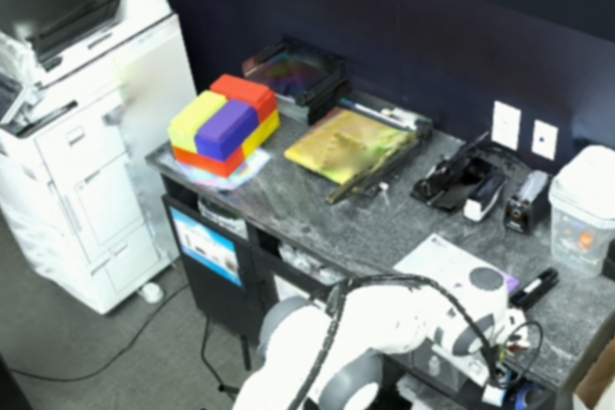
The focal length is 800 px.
The longest measurement of the purple toy brick seen at [233, 133] is around 0.21 meters.
The width of the purple toy brick seen at [233, 133] is 0.12 meters.
